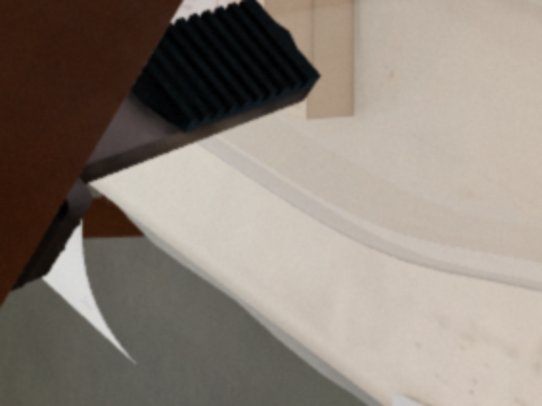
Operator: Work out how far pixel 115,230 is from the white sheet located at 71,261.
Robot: ~118.3 centimetres
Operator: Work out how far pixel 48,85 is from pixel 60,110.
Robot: ~1.1 centimetres
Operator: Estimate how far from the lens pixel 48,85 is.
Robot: The depth is 29.3 centimetres.
